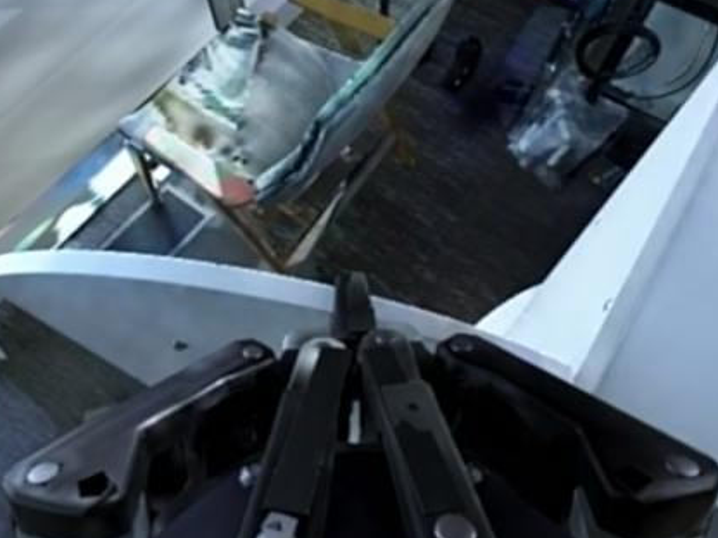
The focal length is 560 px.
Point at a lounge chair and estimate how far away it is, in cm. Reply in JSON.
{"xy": [258, 85], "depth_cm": 175.8}
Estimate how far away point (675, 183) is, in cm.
26.4
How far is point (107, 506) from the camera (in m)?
0.092
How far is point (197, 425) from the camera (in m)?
0.117
